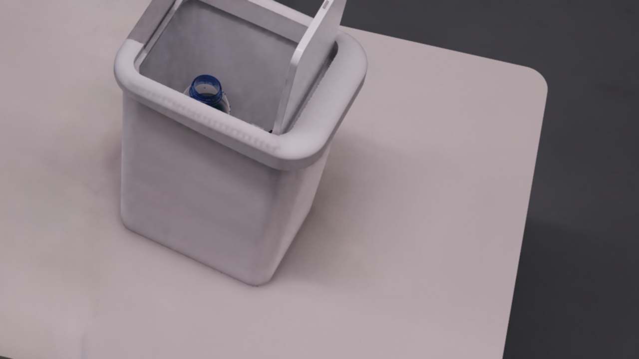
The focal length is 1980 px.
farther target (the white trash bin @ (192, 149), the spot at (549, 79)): the spot at (549, 79)
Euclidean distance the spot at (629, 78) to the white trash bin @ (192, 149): 1.59m
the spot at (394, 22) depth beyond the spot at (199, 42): 1.28m
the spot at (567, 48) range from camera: 3.73m
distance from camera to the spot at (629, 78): 3.71m
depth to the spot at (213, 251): 2.48m
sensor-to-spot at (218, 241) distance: 2.45m
